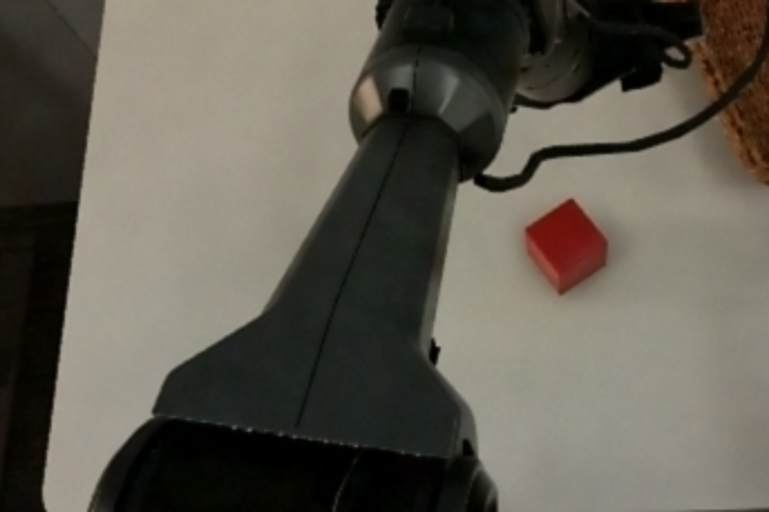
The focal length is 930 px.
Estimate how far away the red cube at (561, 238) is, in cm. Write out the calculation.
Real size: about 6.6 cm
Edges: (543, 215), (589, 276)
Size in the image = sqrt((589 - 543)^2 + (276 - 215)^2) = 76 px
Depth = focal length * real size / size in the image = 930 * 6.6 / 76 = 80.8 cm
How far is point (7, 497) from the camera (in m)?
1.590
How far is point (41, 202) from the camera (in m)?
1.775
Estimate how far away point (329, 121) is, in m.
0.872
